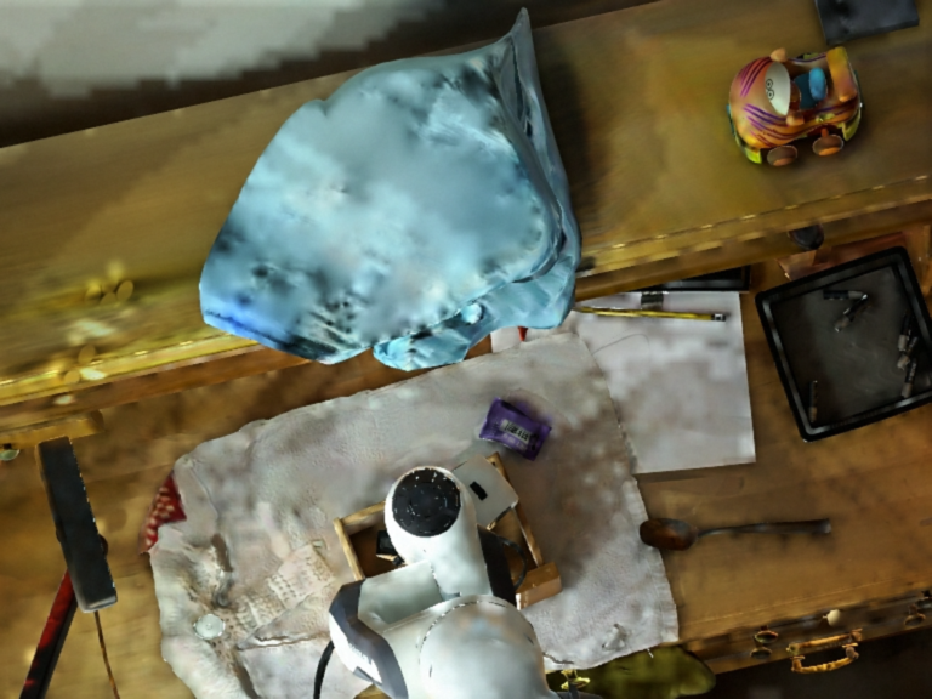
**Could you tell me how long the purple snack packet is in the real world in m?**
0.07 metres

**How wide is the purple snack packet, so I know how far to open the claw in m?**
0.04 metres

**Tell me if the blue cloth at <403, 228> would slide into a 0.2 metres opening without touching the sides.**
no

